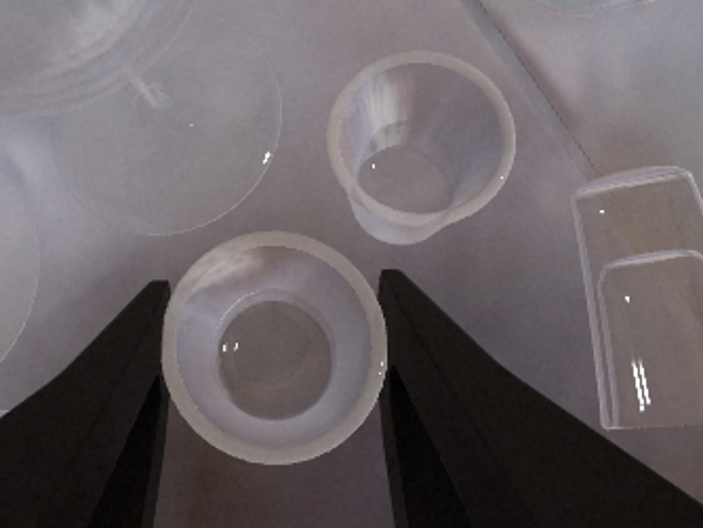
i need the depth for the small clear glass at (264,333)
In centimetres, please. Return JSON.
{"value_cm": 14.0}

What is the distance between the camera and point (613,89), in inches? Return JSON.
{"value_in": 7.4}

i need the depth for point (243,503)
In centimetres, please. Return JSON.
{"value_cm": 17.2}

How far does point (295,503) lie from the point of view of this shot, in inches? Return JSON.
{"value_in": 6.8}

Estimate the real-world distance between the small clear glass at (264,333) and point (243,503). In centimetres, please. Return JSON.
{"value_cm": 5.4}

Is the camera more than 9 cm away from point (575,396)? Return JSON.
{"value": true}

